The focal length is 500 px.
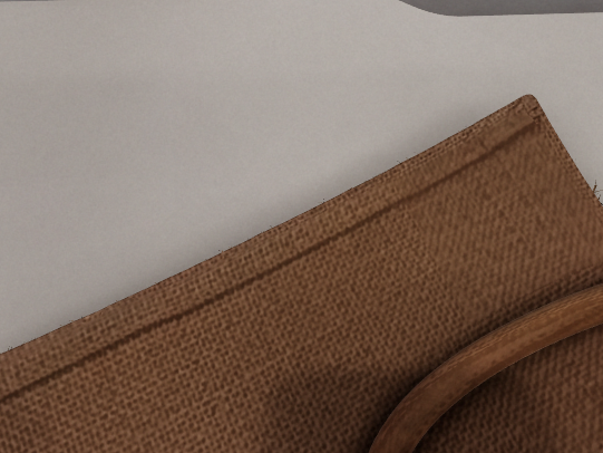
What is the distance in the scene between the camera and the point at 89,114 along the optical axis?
0.29m

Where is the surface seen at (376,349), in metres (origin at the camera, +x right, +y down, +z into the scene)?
(0.030, 0.045, 0.194)

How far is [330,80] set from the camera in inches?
10.86

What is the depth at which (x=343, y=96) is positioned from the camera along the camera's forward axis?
270 millimetres

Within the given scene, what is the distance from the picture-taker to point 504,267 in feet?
0.63

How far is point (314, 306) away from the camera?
0.20m

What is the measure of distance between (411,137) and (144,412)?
0.536 feet

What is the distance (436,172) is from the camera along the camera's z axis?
202 millimetres

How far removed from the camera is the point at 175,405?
0.646 feet

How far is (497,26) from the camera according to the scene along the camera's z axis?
0.27 m

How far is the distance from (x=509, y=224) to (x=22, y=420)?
187 millimetres

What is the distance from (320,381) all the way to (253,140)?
13.0 centimetres

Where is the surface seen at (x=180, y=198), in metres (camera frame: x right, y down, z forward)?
(-0.056, -0.016, 0.262)

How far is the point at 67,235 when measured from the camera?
0.869 ft

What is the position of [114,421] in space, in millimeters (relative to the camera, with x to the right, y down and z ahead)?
(-60, 64, 198)

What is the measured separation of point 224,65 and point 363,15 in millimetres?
88
